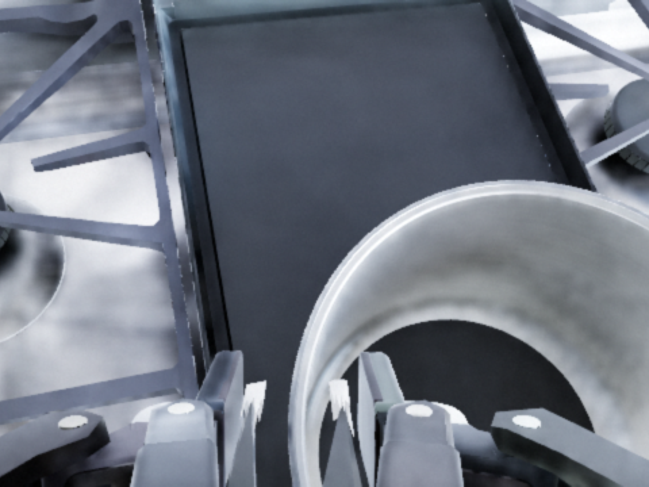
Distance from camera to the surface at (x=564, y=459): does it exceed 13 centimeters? No
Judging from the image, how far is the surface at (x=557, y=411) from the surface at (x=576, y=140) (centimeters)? 25.4 centimeters
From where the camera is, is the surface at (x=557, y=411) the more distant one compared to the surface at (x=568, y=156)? No
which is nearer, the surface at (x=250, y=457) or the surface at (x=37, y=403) The surface at (x=250, y=457)
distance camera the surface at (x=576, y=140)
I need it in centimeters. 48.0 centimeters
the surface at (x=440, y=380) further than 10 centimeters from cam Yes
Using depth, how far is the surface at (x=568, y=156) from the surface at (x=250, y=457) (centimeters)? 32.6 centimeters
